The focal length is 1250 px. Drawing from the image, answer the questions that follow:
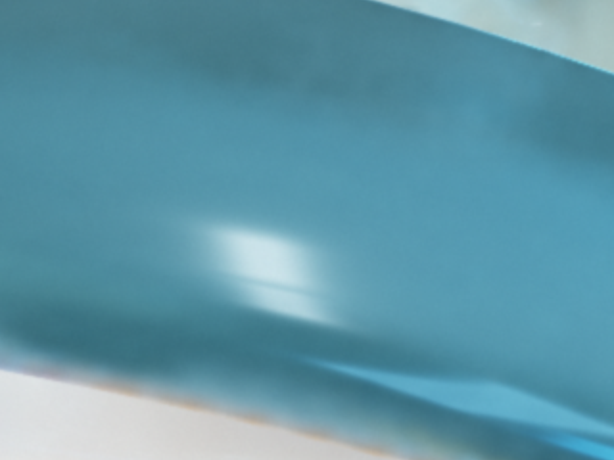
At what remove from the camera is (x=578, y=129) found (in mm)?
81

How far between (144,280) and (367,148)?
1.6cm

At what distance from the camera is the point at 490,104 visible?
8.0 cm

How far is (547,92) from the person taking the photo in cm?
8.1

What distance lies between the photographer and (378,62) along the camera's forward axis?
0.260 feet

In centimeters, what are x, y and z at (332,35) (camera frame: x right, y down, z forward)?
(0.2, -1.2, 8.0)

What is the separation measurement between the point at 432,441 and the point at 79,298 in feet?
0.082

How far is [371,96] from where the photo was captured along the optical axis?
0.078m

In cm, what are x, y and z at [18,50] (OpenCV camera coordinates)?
(-1.8, -1.1, 7.8)

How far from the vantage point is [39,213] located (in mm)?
76

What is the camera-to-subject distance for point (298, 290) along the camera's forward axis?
0.250ft

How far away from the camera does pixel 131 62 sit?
0.254 ft

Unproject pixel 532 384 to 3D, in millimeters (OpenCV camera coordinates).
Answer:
(14, 10, 79)

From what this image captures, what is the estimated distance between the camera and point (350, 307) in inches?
3.02

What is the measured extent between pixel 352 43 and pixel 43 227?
0.023 m

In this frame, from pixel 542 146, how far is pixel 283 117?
0.017 metres

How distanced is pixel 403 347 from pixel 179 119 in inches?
0.78

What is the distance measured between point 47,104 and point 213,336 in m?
0.018
